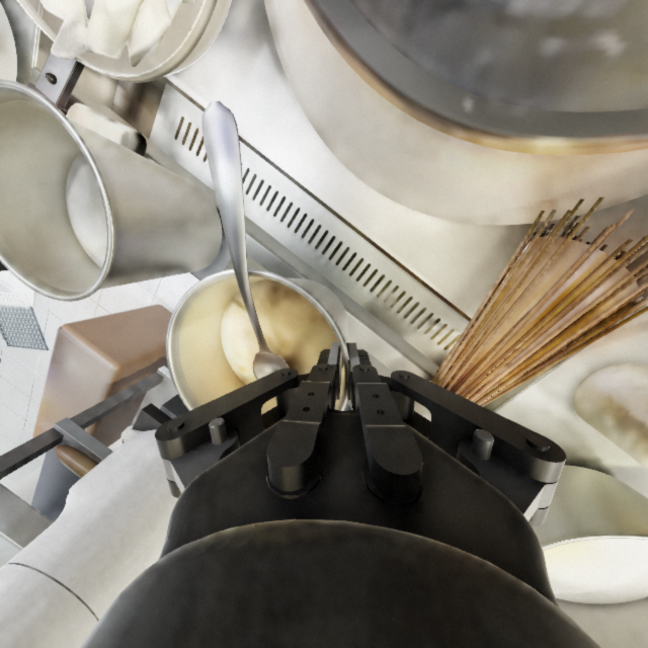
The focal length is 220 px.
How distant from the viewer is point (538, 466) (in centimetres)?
6.1

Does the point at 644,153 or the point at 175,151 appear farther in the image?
the point at 175,151

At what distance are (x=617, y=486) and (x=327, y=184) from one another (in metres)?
0.425

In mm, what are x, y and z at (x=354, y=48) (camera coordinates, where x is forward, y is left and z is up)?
(140, -20, 175)

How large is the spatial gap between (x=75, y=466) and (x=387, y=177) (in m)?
1.018

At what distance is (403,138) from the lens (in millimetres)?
182

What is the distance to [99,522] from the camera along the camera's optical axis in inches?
8.37

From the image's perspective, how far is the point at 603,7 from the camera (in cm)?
9.8

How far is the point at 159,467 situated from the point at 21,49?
47.4 cm

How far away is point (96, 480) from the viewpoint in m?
0.250

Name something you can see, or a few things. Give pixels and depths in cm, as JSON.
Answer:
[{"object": "brown bamboo wok brush", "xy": [537, 306], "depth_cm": 17.8}, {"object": "spoon", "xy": [267, 362], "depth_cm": 17.9}]

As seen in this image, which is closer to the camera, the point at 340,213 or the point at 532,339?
the point at 532,339

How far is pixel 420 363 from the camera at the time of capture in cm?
25.1

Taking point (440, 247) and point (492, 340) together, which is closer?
point (492, 340)

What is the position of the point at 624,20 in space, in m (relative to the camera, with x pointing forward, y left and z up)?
(0.099, -0.134, 0.136)

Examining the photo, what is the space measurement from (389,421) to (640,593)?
422 millimetres

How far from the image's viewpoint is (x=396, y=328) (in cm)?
30.2

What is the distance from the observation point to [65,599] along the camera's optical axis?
17.4 cm
